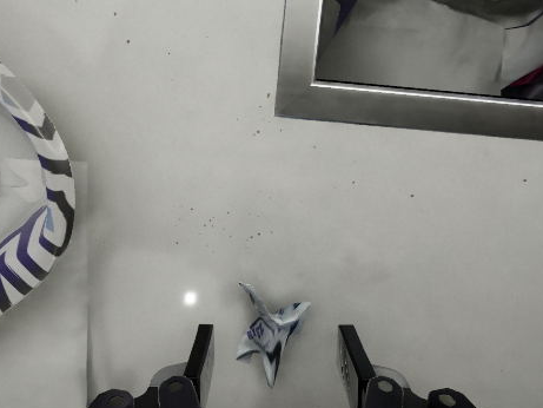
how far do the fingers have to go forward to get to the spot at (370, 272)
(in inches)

0.9

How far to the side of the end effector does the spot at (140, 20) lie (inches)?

left by 2.5

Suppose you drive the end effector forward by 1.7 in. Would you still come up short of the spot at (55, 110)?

no

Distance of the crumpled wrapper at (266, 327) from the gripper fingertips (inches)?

0.6

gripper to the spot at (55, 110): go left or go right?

left

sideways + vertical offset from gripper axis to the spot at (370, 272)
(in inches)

right by 2.0; up by 0.9

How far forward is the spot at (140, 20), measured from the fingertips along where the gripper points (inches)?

0.9

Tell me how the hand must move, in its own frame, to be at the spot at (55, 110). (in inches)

left by 4.2; up by 4.2; forward by 0.9

